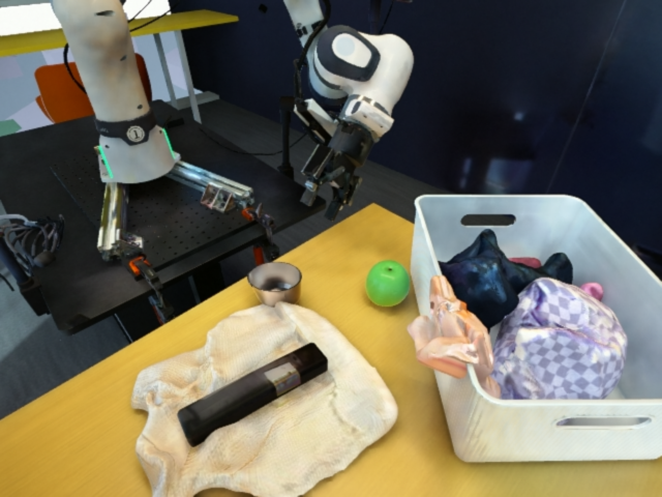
[request] distance camera the green apple seen at (381,280)
(a) 1.158 meters (b) 0.647 meters
[reply] b
[request] Tell me: the peach cloth seen at (443,350) or the black box seen at (277,382), which is nearer the camera?
(a) the peach cloth (b) the black box
[reply] a
[request] Please give distance of the peach cloth seen at (443,350) from the metal cup seen at (286,283).
(a) 0.202 meters (b) 0.364 meters
[reply] b
[request] Distance from camera: which is greater, pixel (500,295) or the metal cup seen at (286,283)?
(a) pixel (500,295) (b) the metal cup seen at (286,283)
[reply] b
